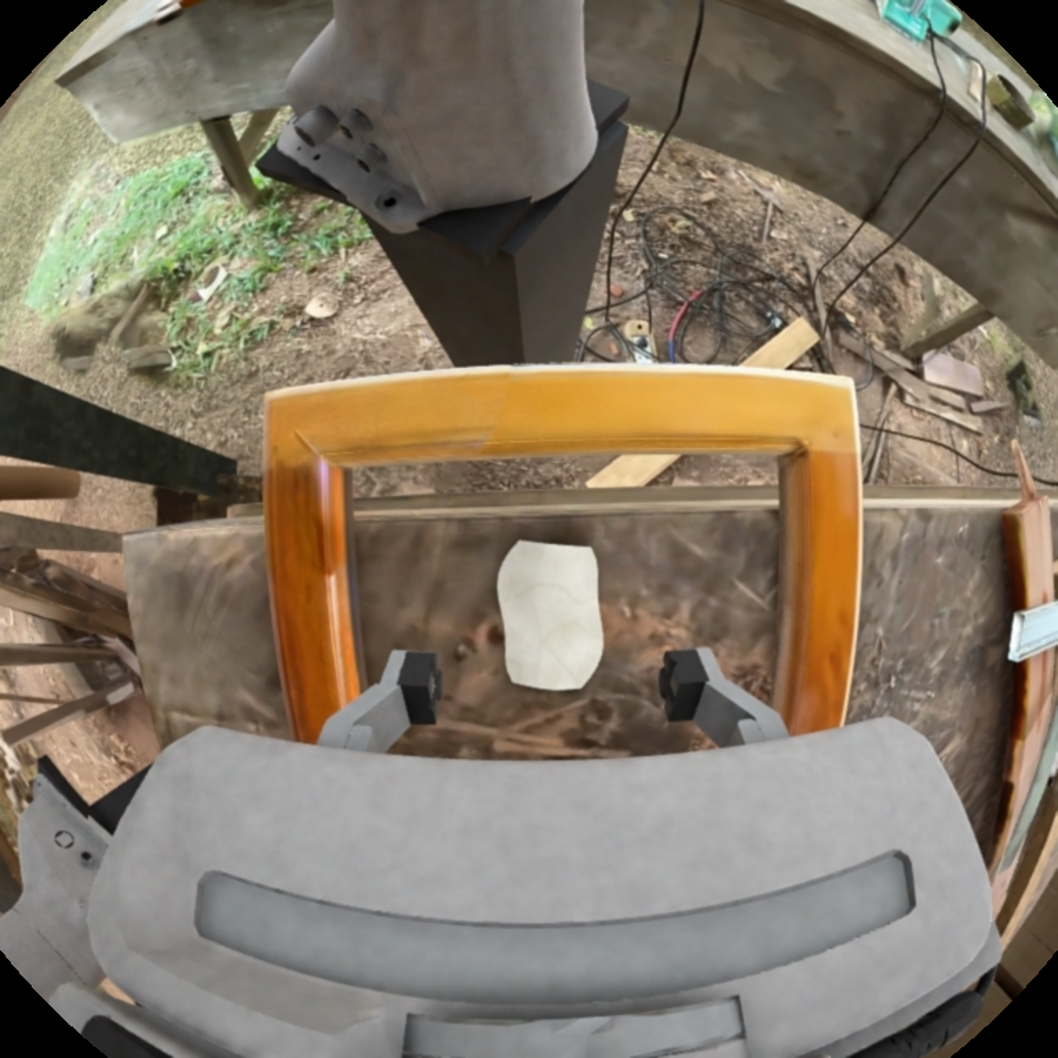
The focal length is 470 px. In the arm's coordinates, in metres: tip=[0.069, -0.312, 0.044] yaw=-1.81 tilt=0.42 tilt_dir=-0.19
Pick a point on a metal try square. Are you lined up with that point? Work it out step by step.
Metal try square: at (1032, 623)
Going straight down, the gripper lands at: (547, 607)
Gap right in the image ~ 0.370 m
Gap up in the image ~ -0.029 m
Image right, in the arm's axes = (cos(yaw), sin(yaw)) = (cos(-1.81), sin(-1.81)) = (-0.237, -0.972)
Image up, in the arm's axes = (-sin(yaw), cos(yaw)) = (0.972, -0.237)
Move = gap right * image right + gap up * image up = 0.370 * (-0.237, -0.972) + (-0.029) * (0.972, -0.237) = (-0.116, -0.353) m
Goal = tip + move = (0.069, -0.312) + (-0.116, -0.353) = (-0.047, -0.665) m
Distance to move = sqrt((-0.116)**2 + (-0.353)**2) = 0.372 m
Lined up (within 0.02 m)? 0.372 >= 0.02, so no
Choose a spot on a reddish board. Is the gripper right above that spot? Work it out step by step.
Reddish board: at (1025, 695)
Going straight down, the gripper lands at: (547, 607)
Gap right in the image ~ 0.411 m
Gap up in the image ~ -0.098 m
Image right, in the arm's axes = (cos(yaw), sin(yaw)) = (cos(-1.81), sin(-1.81)) = (-0.237, -0.972)
Image up, in the arm's axes = (-sin(yaw), cos(yaw)) = (0.972, -0.237)
Move = gap right * image right + gap up * image up = 0.411 * (-0.237, -0.972) + (-0.098) * (0.972, -0.237) = (-0.193, -0.376) m
Goal = tip + move = (0.069, -0.312) + (-0.193, -0.376) = (-0.124, -0.688) m
Distance to move = sqrt((-0.193)**2 + (-0.376)**2) = 0.423 m
Lined up (within 0.02 m)? 0.423 >= 0.02, so no
